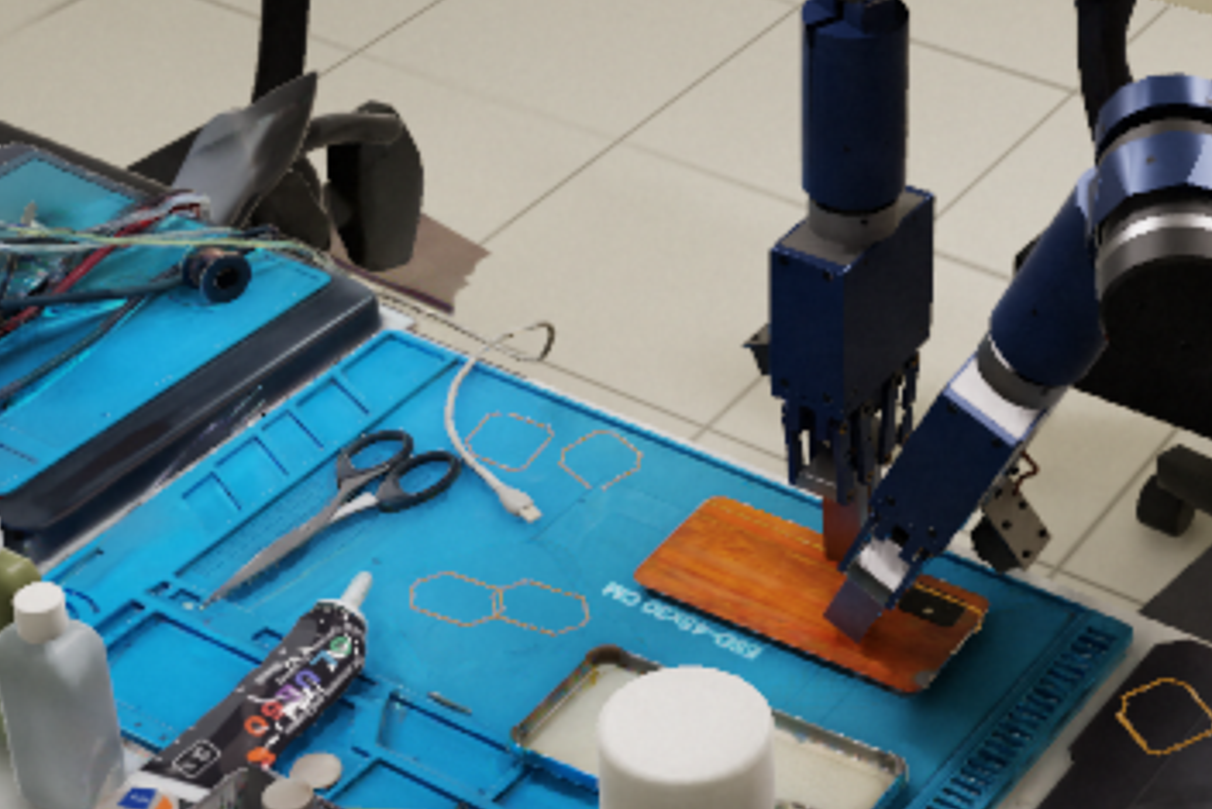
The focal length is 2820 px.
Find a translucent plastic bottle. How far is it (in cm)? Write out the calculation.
Position in the image: (46, 683)
Edges: (7, 728), (116, 708)
Span in pixels = √((116 - 7)² + (728 - 708)²) = 111 px
True span ≈ 4.7 cm
Distance from the camera = focal length × true span / span in pixels = 2820 × 4.7 / 111 = 119.4 cm
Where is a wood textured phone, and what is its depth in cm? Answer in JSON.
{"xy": [731, 583], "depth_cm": 136.3}
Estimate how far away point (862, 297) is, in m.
1.266
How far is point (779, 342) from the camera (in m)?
1.282
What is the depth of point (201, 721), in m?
1.276
